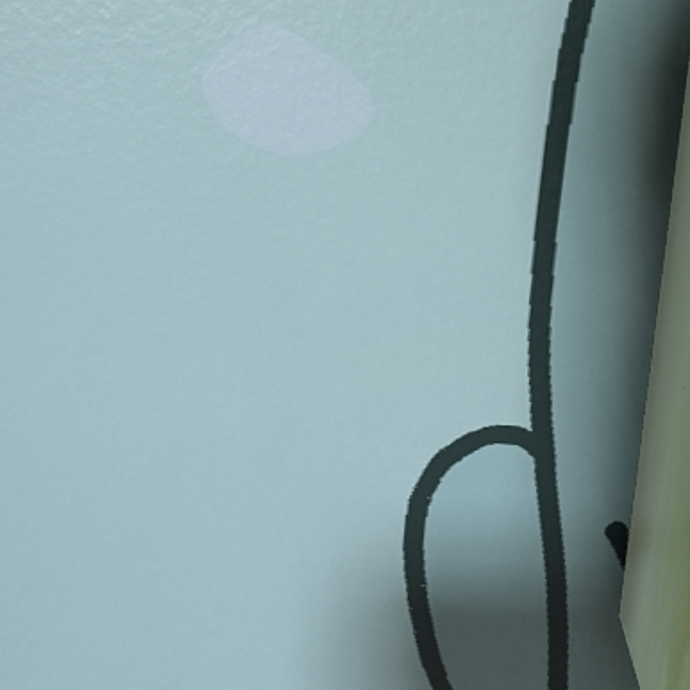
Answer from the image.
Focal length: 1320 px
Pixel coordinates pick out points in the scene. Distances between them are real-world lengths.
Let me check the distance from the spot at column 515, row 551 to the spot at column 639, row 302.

3.9 cm.

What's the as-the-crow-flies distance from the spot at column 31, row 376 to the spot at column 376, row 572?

5.4 cm.

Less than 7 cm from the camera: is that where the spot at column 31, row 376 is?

No.

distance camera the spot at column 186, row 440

17.9 cm.

